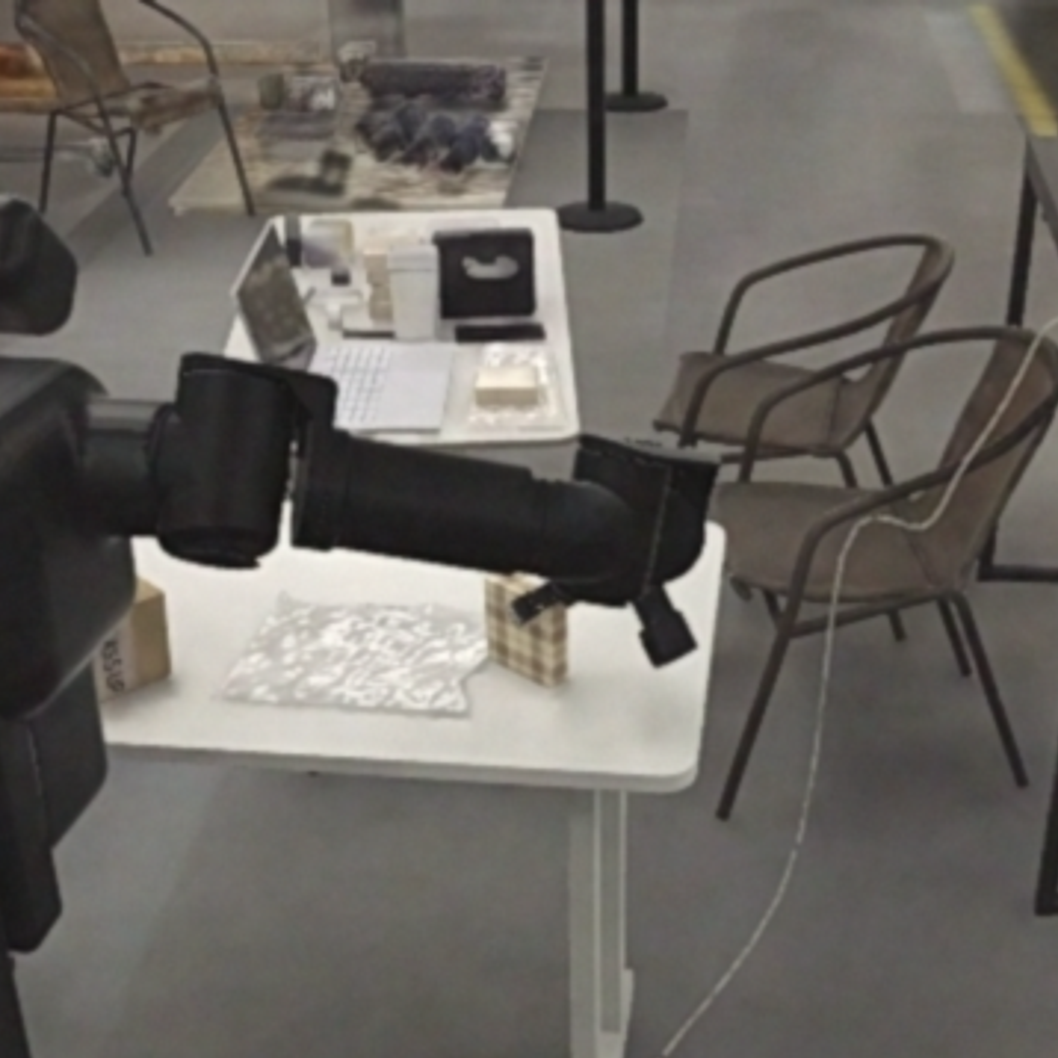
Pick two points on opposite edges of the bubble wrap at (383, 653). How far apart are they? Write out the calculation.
Real span ~ 26.6 cm
Edge pixels: (248, 645), (481, 659)
Span in the image = sqrt((481 - 248)**2 + (659 - 645)**2) = 233 px
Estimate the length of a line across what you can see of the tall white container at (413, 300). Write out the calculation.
Real span ~ 16.2 cm
Edge pixels: (411, 245), (415, 339)
Span in the image = sqrt((415 - 411)**2 + (339 - 245)**2) = 94 px
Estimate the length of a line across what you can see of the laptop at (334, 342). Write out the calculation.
Real span ~ 37.4 cm
Edge pixels: (239, 277), (443, 417)
Span in the image = sqrt((443 - 239)**2 + (417 - 277)**2) = 247 px
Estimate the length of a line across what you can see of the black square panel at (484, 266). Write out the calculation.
Real span ~ 15.8 cm
Edge pixels: (484, 228), (484, 318)
Span in the image = 318 - 228 = 90 px
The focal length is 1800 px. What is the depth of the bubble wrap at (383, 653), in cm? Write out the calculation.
Distance from the camera = focal length * real span / span in the image = 1800 * 26.6 / 233 = 205.5 cm
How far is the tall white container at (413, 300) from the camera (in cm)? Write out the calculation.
Distance from the camera = focal length * real span / span in the image = 1800 * 16.2 / 94 = 310.2 cm
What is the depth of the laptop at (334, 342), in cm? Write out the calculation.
Distance from the camera = focal length * real span / span in the image = 1800 * 37.4 / 247 = 272.6 cm
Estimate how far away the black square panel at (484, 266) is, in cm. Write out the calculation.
Distance from the camera = focal length * real span / span in the image = 1800 * 15.8 / 90 = 316.0 cm
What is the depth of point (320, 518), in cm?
127.6
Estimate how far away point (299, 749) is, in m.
1.841
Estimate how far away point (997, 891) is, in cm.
294.0
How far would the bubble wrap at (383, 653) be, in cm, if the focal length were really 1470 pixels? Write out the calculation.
Distance from the camera = focal length * real span / span in the image = 1470 * 26.6 / 233 = 167.8 cm
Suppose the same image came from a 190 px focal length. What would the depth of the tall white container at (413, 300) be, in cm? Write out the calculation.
Distance from the camera = focal length * real span / span in the image = 190 * 16.2 / 94 = 32.7 cm
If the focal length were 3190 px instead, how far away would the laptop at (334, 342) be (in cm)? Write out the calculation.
Distance from the camera = focal length * real span / span in the image = 3190 * 37.4 / 247 = 483.0 cm
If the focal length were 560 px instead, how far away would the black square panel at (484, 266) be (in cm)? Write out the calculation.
Distance from the camera = focal length * real span / span in the image = 560 * 15.8 / 90 = 98.3 cm
